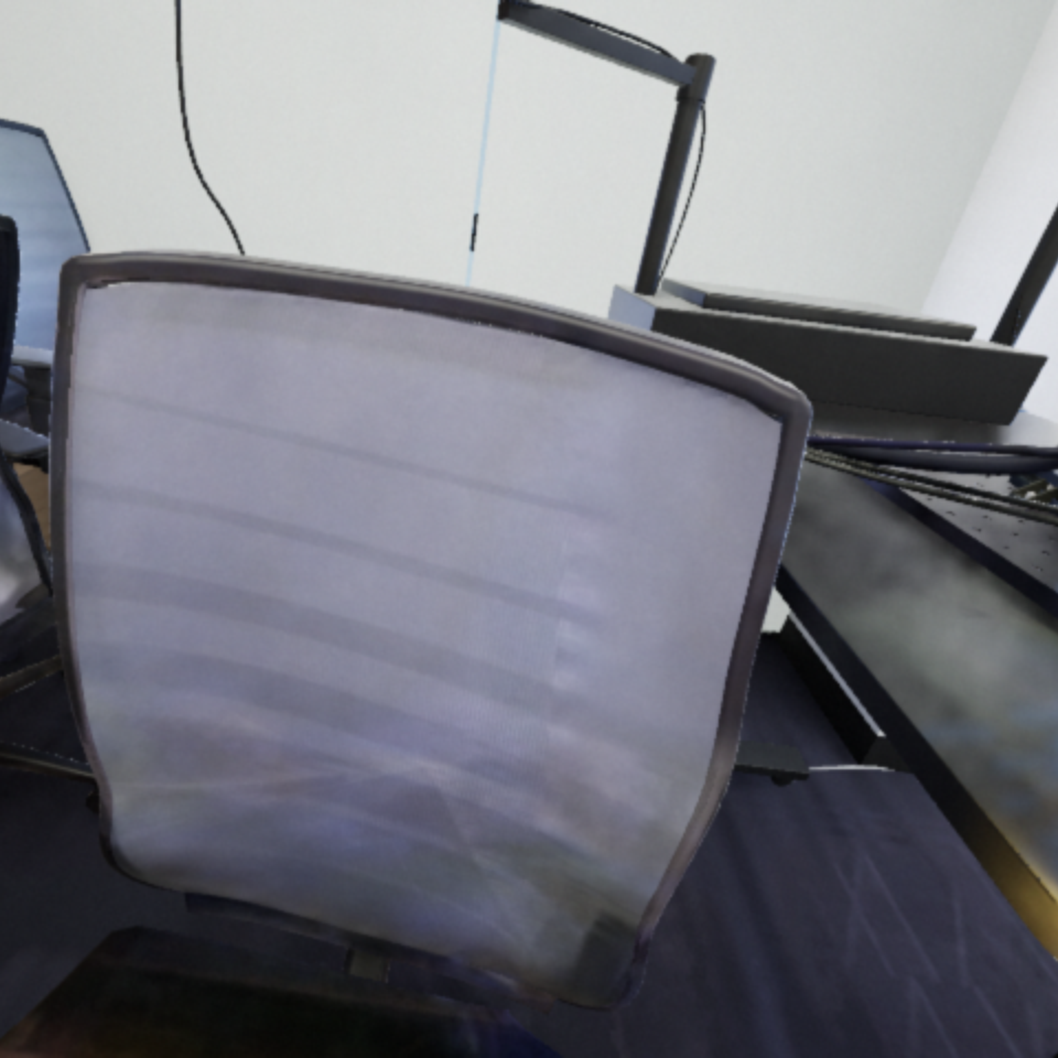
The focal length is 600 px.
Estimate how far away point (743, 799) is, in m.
1.319
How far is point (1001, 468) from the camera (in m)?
0.376
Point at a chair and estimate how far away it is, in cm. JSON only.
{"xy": [344, 503], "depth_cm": 39.6}
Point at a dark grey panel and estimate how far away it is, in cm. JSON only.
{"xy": [750, 300], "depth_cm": 76.4}
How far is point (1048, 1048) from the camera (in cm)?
95.0
